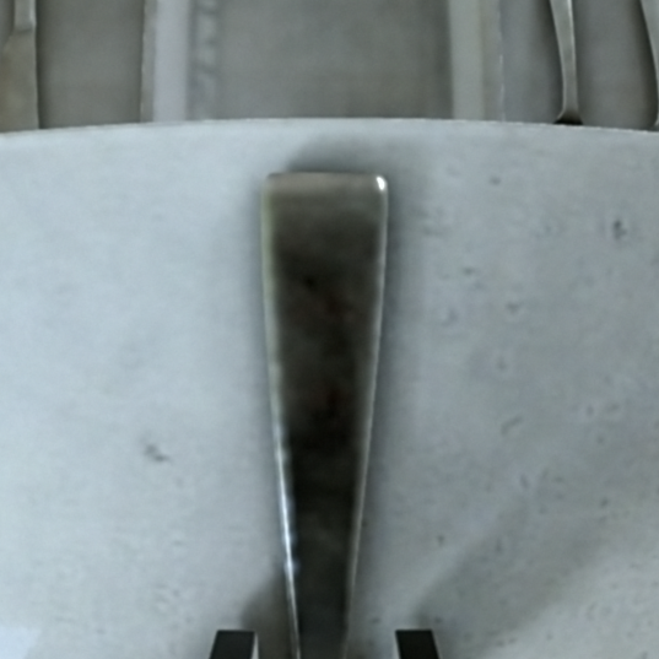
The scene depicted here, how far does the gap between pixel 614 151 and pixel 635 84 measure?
0.623 ft

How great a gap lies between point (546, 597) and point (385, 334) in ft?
0.194

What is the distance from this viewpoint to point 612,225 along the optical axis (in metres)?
0.113

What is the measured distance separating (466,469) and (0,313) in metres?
0.086

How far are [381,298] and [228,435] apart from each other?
35 mm

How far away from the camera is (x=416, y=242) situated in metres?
0.113

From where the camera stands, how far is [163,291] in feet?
0.373

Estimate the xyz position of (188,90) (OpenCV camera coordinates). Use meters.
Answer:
(-0.055, -0.093, 0.258)

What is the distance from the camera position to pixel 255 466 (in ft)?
0.384

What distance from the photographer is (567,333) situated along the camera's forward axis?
115 millimetres

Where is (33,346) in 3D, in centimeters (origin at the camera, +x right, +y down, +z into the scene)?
(-5.1, 0.3, 11.4)

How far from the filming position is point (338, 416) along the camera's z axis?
0.109 m

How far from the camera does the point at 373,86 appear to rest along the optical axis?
26.6 cm

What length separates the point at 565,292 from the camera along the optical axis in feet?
0.376

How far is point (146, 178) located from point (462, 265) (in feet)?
0.178

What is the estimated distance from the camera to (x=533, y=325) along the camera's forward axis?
11.5 centimetres

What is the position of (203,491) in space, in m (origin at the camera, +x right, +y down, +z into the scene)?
(-0.022, 0.028, 0.118)
